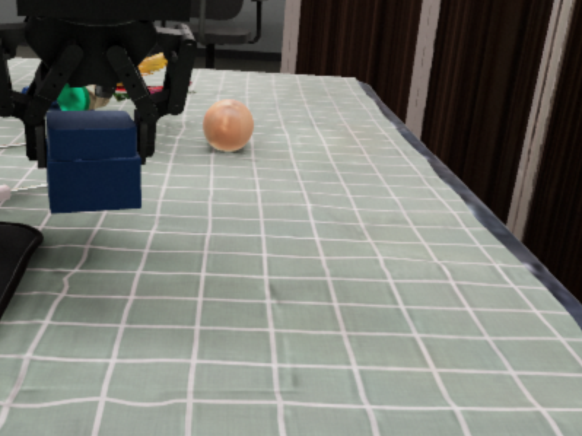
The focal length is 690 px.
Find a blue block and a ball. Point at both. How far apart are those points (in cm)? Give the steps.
Blue block: pixel (75, 139), depth: about 46.9 cm
Ball: pixel (229, 123), depth: about 79.9 cm
Difference in the image plane: about 9.7 cm
Depth difference = 79.9 - 46.9 = 33.0 cm
Straight-line distance = sqrt(difference in the image plane^2 + depth difference^2) = sqrt(9.7^2 + 33.0^2) = 34.4 cm
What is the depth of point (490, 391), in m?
0.398
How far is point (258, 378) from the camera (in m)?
0.394
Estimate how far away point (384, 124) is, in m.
1.021
